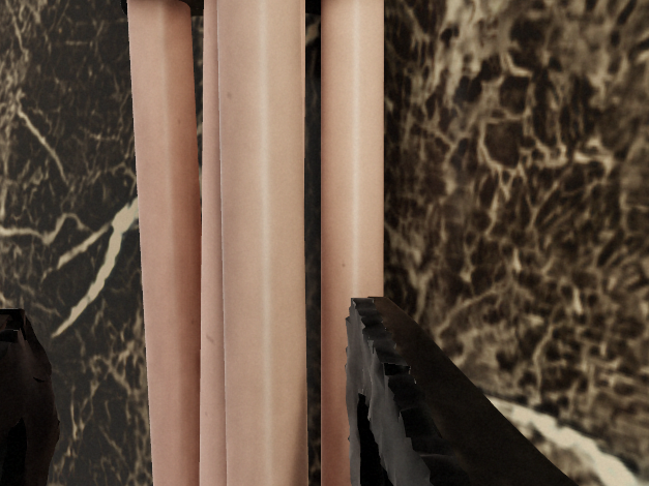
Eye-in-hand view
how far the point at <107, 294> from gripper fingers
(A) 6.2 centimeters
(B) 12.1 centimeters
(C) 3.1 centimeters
B
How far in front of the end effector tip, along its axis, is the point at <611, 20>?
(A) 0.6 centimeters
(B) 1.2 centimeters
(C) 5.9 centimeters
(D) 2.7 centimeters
C
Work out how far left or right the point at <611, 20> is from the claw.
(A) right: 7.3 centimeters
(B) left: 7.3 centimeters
A
